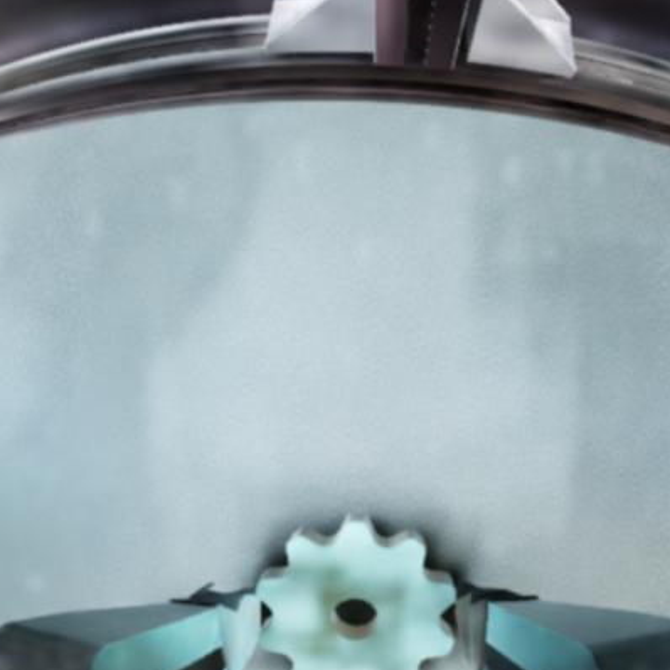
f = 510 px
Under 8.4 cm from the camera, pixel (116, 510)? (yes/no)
No
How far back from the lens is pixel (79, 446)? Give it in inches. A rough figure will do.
5
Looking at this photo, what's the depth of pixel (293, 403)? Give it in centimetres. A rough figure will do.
13
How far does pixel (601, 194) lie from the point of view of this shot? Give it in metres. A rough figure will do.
0.13
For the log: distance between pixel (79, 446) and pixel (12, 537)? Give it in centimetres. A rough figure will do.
4
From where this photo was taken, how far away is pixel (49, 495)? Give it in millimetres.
135
